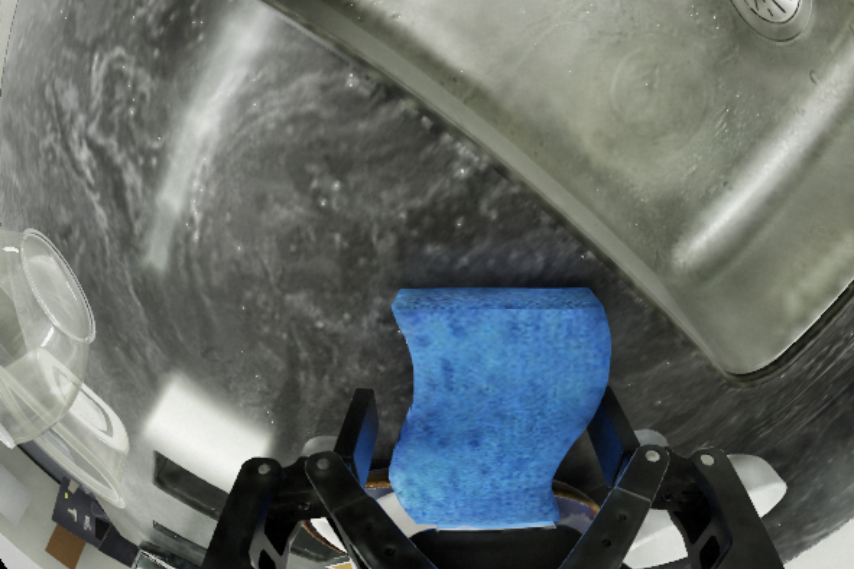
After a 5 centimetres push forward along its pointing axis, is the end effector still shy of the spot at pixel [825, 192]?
Yes.

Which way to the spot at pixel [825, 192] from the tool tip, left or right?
Right.

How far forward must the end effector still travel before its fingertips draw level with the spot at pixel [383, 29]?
10.2 centimetres.

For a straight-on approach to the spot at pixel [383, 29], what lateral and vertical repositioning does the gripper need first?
5.7 centimetres left / 17.4 centimetres up.

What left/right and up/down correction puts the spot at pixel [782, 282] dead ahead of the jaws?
21.7 centimetres right / 2.4 centimetres up.

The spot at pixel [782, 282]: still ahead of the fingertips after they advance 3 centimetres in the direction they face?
Yes.

